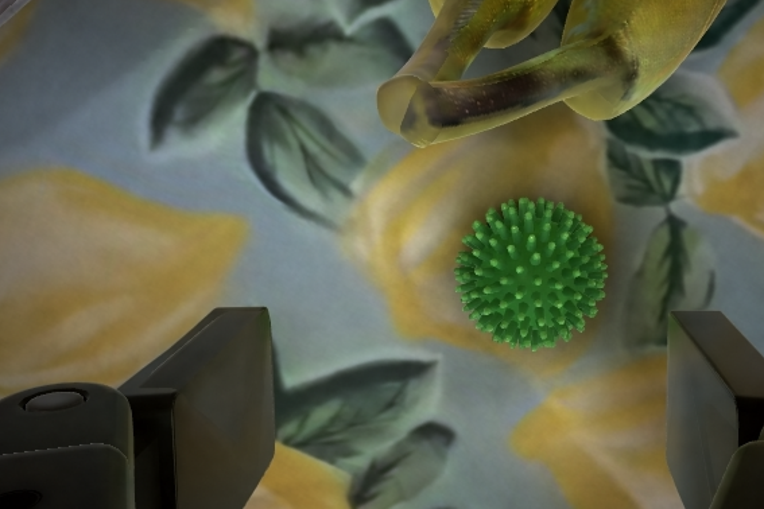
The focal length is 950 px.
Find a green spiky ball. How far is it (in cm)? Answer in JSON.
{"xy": [551, 256], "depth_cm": 22.5}
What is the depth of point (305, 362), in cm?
25.4
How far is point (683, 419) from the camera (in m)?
0.115
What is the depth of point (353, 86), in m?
0.235
